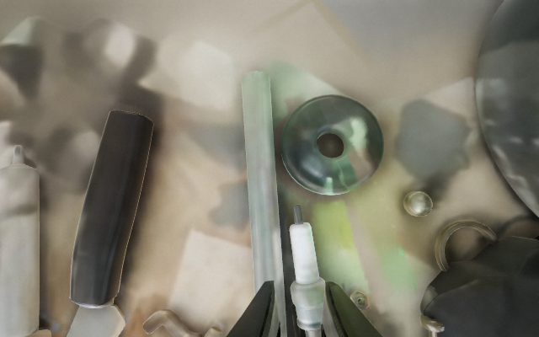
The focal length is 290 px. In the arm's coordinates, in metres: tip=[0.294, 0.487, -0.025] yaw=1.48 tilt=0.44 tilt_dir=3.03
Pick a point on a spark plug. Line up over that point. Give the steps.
Spark plug: pixel (310, 312)
Going straight down, the gripper lands at: (294, 271)
Error right in the picture ≈ 0.006 m
Error up in the picture ≈ -0.013 m
Picture right, in the arm's axes = (cos(yaw), sin(yaw)) = (cos(1.48), sin(1.48)) = (0.091, 0.996)
Picture up, in the arm's axes = (-sin(yaw), cos(yaw)) = (-0.996, 0.091)
Move = error right × picture right + error up × picture up = 0.006 × (0.091, 0.996) + (-0.013) × (-0.996, 0.091) = (0.013, 0.005) m
Goal = tip + move = (0.294, 0.487) + (0.013, 0.005) = (0.307, 0.492) m
Length of the move = √(0.013² + 0.005²) = 0.014 m
Lined up already (within 0.02 m)? 0.014 < 0.02, so yes
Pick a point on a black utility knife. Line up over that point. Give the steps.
Black utility knife: pixel (90, 268)
Going straight down, the gripper lands at: (294, 271)
Error right in the picture ≈ -0.085 m
Error up in the picture ≈ 0.005 m
Picture right, in the arm's axes = (cos(yaw), sin(yaw)) = (cos(1.48), sin(1.48)) = (0.091, 0.996)
Picture up, in the arm's axes = (-sin(yaw), cos(yaw)) = (-0.996, 0.091)
Move = error right × picture right + error up × picture up = -0.085 × (0.091, 0.996) + 0.005 × (-0.996, 0.091) = (-0.013, -0.084) m
Goal = tip + move = (0.294, 0.487) + (-0.013, -0.084) = (0.281, 0.403) m
Length of the move = √((-0.013)² + (-0.084)²) = 0.085 m
Lined up already (within 0.02 m)? 0.085 ≥ 0.02, so no
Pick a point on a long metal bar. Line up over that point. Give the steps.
Long metal bar: pixel (265, 254)
Going straight down, the gripper lands at: (294, 271)
Error right in the picture ≈ -0.012 m
Error up in the picture ≈ 0.009 m
Picture right, in the arm's axes = (cos(yaw), sin(yaw)) = (cos(1.48), sin(1.48)) = (0.091, 0.996)
Picture up, in the arm's axes = (-sin(yaw), cos(yaw)) = (-0.996, 0.091)
Move = error right × picture right + error up × picture up = -0.012 × (0.091, 0.996) + 0.009 × (-0.996, 0.091) = (-0.010, -0.011) m
Goal = tip + move = (0.294, 0.487) + (-0.010, -0.011) = (0.284, 0.476) m
Length of the move = √((-0.010)² + (-0.011)²) = 0.015 m
Lined up already (within 0.02 m)? 0.015 < 0.02, so yes
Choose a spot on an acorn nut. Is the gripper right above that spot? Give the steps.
Acorn nut: pixel (414, 205)
Going straight down, the gripper lands at: (294, 271)
Error right in the picture ≈ 0.053 m
Error up in the picture ≈ 0.029 m
Picture right, in the arm's axes = (cos(yaw), sin(yaw)) = (cos(1.48), sin(1.48)) = (0.091, 0.996)
Picture up, in the arm's axes = (-sin(yaw), cos(yaw)) = (-0.996, 0.091)
Move = error right × picture right + error up × picture up = 0.053 × (0.091, 0.996) + 0.029 × (-0.996, 0.091) = (-0.024, 0.055) m
Goal = tip + move = (0.294, 0.487) + (-0.024, 0.055) = (0.270, 0.542) m
Length of the move = √((-0.024)² + 0.055²) = 0.060 m
Lined up (within 0.02 m)? 0.060 ≥ 0.02, so no
